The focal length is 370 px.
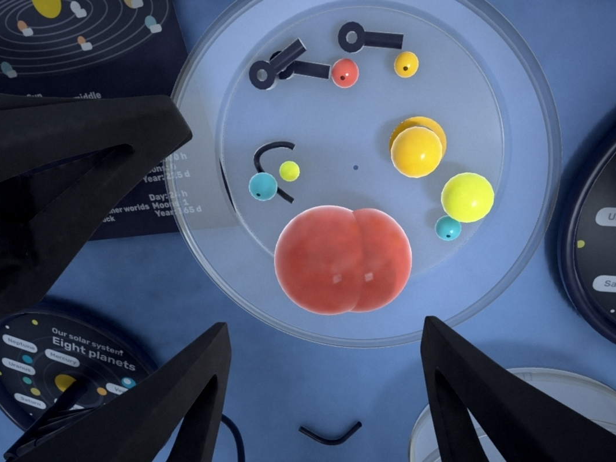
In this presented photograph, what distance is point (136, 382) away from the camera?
22.3 cm

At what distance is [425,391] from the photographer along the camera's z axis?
0.624 feet

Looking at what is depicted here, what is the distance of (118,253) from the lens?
0.19 m

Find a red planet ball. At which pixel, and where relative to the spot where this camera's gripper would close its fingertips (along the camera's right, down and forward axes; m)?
(374,266), offset (0.017, -0.020, 0.012)

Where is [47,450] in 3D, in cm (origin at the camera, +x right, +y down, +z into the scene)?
(-3.9, 3.3, 5.9)

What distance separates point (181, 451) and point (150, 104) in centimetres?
8.6

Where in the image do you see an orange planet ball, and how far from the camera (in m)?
(419,157), 0.123 m

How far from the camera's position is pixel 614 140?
0.12m

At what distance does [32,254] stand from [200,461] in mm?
76

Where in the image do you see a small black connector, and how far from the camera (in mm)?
[322,71], 130 mm

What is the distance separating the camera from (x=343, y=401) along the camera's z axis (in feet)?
0.67

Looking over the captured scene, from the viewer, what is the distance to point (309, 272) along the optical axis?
0.405ft

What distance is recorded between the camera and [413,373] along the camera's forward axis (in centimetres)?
18.7

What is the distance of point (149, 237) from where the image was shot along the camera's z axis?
0.600ft

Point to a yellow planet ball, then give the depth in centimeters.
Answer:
[474,200], 12.5 centimeters

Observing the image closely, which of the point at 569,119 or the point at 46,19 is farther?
the point at 46,19

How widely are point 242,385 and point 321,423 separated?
0.165 ft

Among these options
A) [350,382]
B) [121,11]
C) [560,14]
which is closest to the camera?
[560,14]

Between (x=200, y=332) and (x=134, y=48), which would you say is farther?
(x=200, y=332)

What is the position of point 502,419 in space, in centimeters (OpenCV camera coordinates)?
(3.4, 3.3, 6.3)

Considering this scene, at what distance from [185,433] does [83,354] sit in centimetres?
16.0
